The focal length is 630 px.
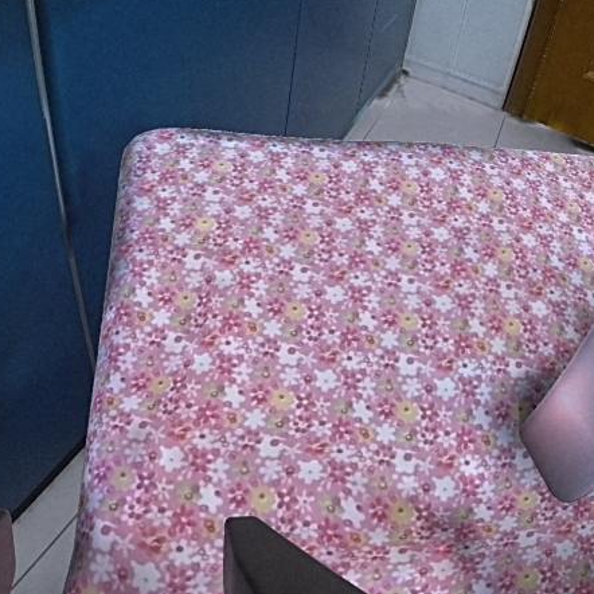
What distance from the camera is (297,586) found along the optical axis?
0.057 metres

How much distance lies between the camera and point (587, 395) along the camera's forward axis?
290 millimetres

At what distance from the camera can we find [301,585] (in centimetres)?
5.7

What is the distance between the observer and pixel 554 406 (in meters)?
0.315

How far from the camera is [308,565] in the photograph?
0.063 metres
